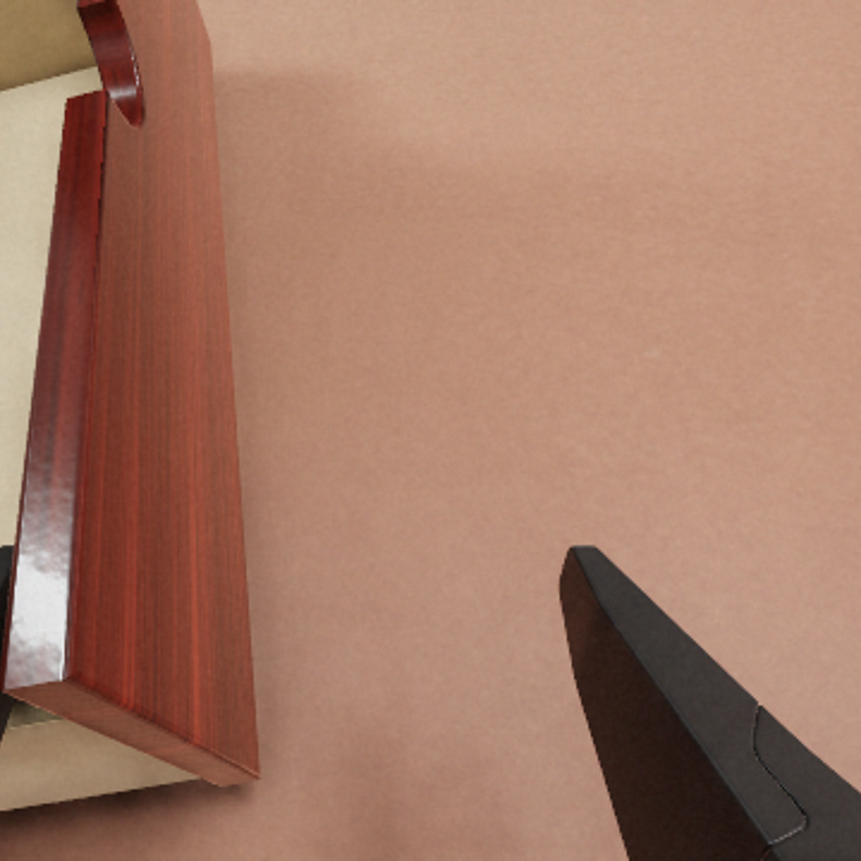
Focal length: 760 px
[request] How far should the hand move laterally to line up with the surface at (328, 718)? (Unit: mm)
[reply] Right by 5 mm
[request] How far should the hand move laterally to line up with the surface at (104, 118)? (Unit: mm)
[reply] Left by 45 mm
[request] What is the projected distance from the fingertips to the surface at (271, 582) along the approach direction? (Unit: mm)
[reply] 64 mm
[request] Align with the surface at (271, 582): left or right?
[reply] Left
